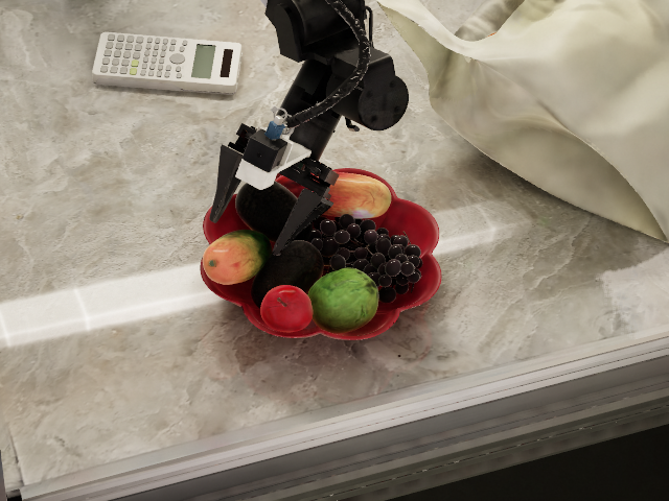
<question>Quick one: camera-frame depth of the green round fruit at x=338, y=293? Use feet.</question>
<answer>6.2</answer>
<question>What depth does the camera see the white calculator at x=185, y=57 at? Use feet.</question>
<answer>7.3</answer>
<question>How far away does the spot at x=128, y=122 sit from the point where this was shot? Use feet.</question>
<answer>7.1</answer>
